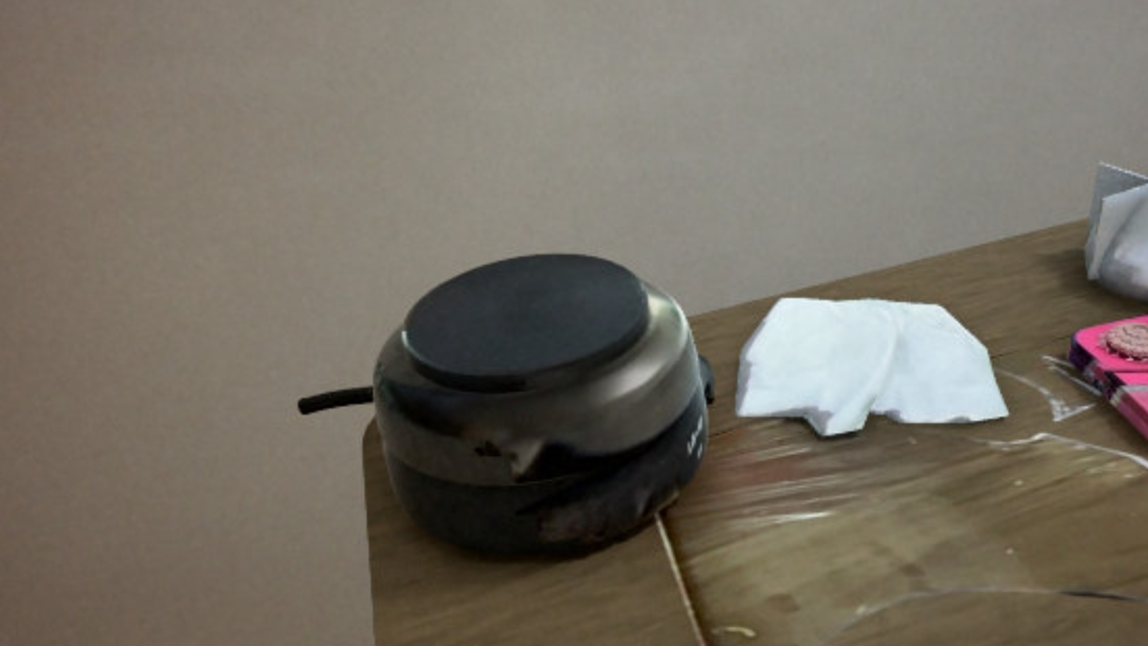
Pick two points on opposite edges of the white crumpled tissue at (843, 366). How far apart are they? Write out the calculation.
Real size: about 12.6 cm
Endpoints: (739, 364), (993, 371)
Size in the image = sqrt((993 - 739)^2 + (371 - 364)^2) = 254 px
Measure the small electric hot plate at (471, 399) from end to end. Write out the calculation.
Real size: about 14.5 cm
Endpoints: (408, 515), (669, 296)
Size in the image = sqrt((669 - 408)^2 + (515 - 296)^2) = 341 px
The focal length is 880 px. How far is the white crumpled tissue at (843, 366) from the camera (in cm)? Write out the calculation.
Depth = focal length * real size / size in the image = 880 * 12.6 / 254 = 43.7 cm
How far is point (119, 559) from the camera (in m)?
0.795
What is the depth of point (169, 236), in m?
0.674
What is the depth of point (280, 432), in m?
0.785
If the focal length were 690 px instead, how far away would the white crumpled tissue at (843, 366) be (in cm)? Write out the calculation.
Depth = focal length * real size / size in the image = 690 * 12.6 / 254 = 34.2 cm
